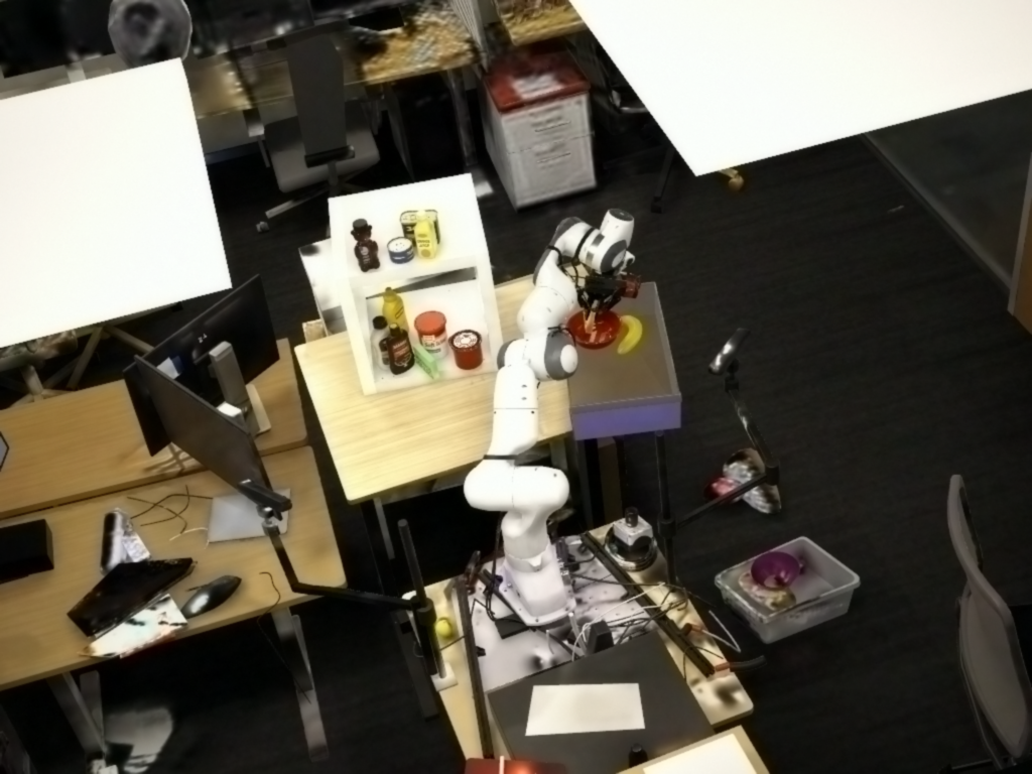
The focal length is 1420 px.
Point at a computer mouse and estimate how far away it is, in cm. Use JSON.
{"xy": [228, 583], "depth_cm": 385.1}
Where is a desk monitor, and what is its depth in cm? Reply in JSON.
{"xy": [197, 418], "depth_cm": 385.0}
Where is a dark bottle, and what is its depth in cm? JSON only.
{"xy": [399, 346], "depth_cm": 391.2}
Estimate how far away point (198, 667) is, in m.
4.644
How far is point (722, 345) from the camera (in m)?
5.541
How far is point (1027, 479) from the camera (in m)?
4.837
